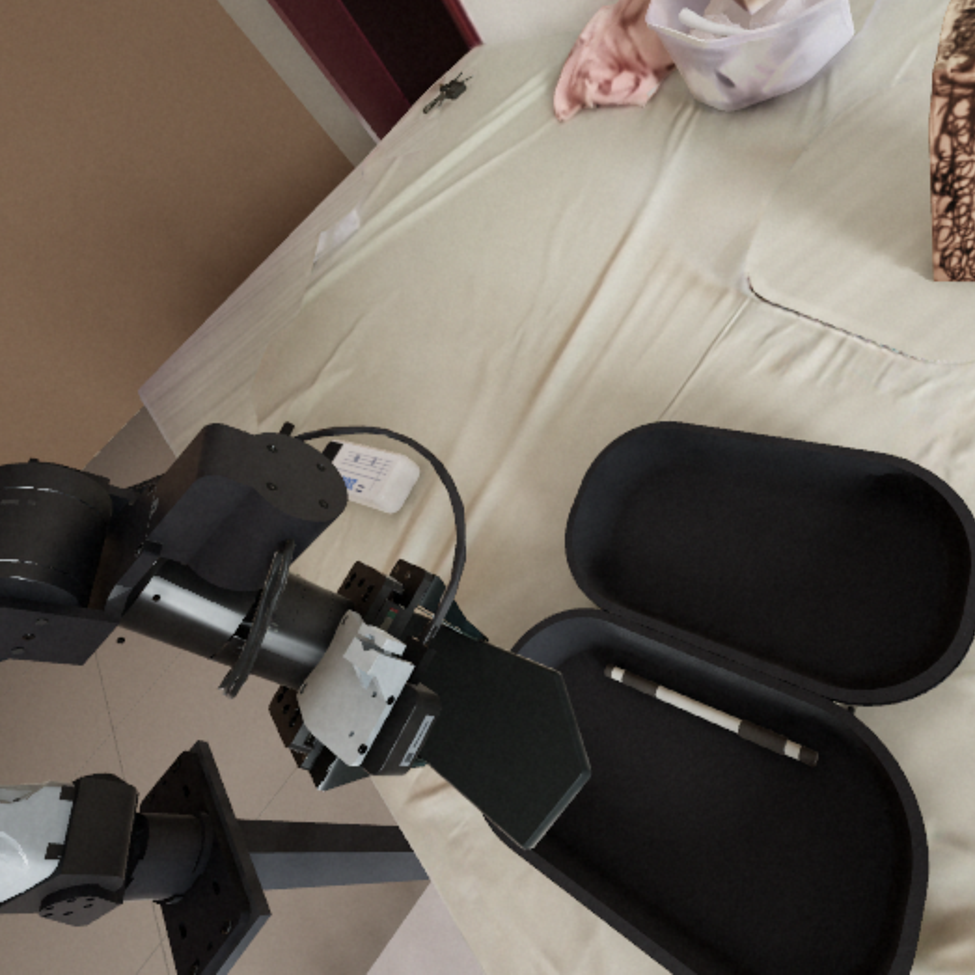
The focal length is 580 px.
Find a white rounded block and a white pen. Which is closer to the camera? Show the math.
White rounded block: pixel (377, 480), depth ~ 68.3 cm
White pen: pixel (782, 748), depth ~ 38.3 cm
Depths: 38.3 < 68.3
Closer to the camera: white pen
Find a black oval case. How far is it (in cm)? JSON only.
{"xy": [770, 550], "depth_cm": 45.8}
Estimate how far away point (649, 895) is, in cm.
37.7
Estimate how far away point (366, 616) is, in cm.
33.7
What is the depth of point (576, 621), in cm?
46.8
